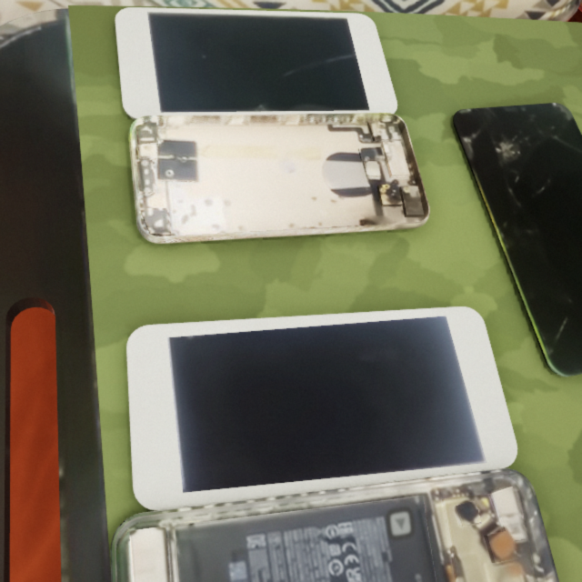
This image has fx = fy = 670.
The distance from the camera to the empty gold phone housing at [368, 175] is 32.5 cm.
Comparing how far the point at [374, 457] and the point at [169, 112] are from the camera, the nearer is the point at [374, 457].
From the viewpoint of this photo, the point at [140, 410] is 25.8 cm away.
Of the point at [169, 38] and the point at [207, 356], the one in front from the camera's view is the point at [207, 356].
